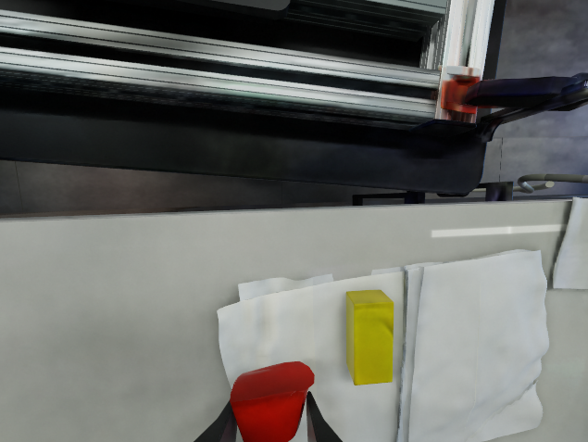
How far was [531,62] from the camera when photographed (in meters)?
1.18

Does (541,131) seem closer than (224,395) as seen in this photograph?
No

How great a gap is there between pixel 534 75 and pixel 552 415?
1400 mm

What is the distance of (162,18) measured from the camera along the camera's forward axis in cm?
22.9

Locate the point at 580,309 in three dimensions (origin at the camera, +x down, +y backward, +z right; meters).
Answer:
(0.084, -0.259, 0.265)

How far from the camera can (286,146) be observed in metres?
0.25

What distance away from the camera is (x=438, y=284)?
0.763 feet

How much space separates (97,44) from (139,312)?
0.19m

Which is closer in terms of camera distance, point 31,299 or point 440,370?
point 31,299

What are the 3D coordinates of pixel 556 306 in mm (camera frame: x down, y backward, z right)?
(79, -254, 239)

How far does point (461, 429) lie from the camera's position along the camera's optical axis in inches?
9.77

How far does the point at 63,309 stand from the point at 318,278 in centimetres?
19.1

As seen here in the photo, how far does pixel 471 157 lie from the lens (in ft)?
0.91

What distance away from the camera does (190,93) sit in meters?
0.20

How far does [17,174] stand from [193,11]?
1.15m

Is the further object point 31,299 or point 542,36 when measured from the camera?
point 542,36

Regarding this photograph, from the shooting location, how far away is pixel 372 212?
223 mm
